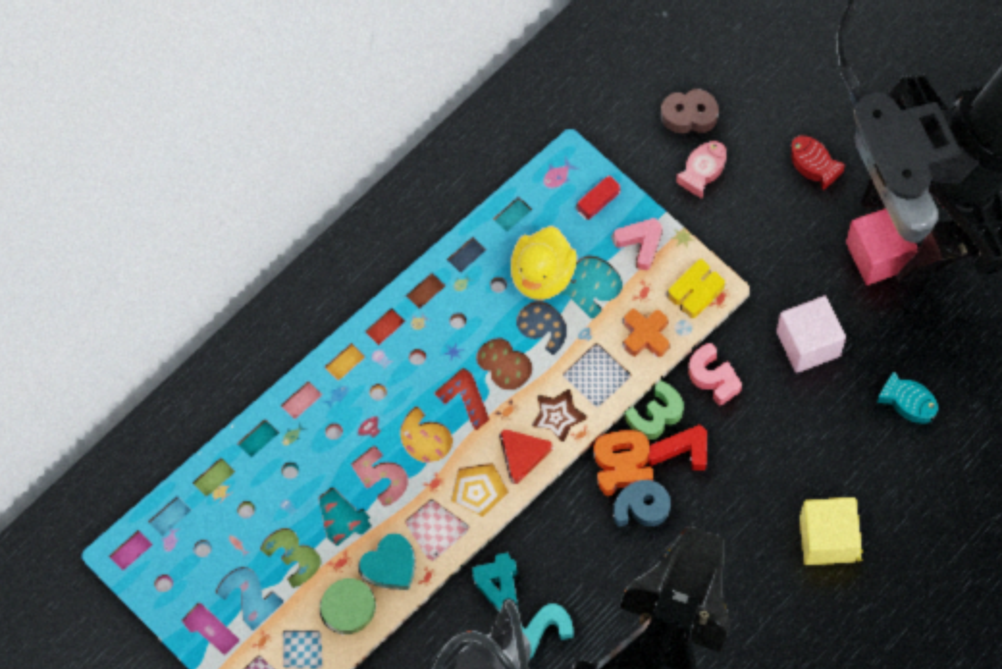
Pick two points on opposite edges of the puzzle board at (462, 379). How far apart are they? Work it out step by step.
True span ≈ 44.2 cm
Edge pixels: (173, 652), (653, 200)
Span in pixels = √((653 - 173)² + (652 - 200)²) = 659 px
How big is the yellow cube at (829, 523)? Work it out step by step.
True span ≈ 4.3 cm
Edge pixels: (828, 499), (832, 562)
Span in pixels = √((832 - 828)² + (562 - 499)²) = 63 px
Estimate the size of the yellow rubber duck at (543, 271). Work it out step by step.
True span ≈ 4.9 cm
Edge pixels: (543, 227), (543, 298)
Span in pixels = 298 - 227 = 71 px
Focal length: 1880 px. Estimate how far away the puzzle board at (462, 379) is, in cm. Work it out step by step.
Depth = focal length · true span / span in pixels = 1880 · 44.2 / 659 = 126.1 cm
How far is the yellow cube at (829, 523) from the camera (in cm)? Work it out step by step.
Depth = focal length · true span / span in pixels = 1880 · 4.3 / 63 = 128.3 cm
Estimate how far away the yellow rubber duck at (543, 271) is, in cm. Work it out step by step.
Depth = focal length · true span / span in pixels = 1880 · 4.9 / 71 = 129.7 cm
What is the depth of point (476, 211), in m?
1.307
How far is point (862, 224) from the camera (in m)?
1.289
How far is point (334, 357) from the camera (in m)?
1.265
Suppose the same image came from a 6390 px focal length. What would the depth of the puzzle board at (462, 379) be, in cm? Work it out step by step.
Depth = focal length · true span / span in pixels = 6390 · 44.2 / 659 = 428.6 cm
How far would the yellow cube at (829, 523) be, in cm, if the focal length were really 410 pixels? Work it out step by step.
Depth = focal length · true span / span in pixels = 410 · 4.3 / 63 = 28.0 cm
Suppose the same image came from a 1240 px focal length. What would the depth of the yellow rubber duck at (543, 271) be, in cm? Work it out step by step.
Depth = focal length · true span / span in pixels = 1240 · 4.9 / 71 = 85.6 cm
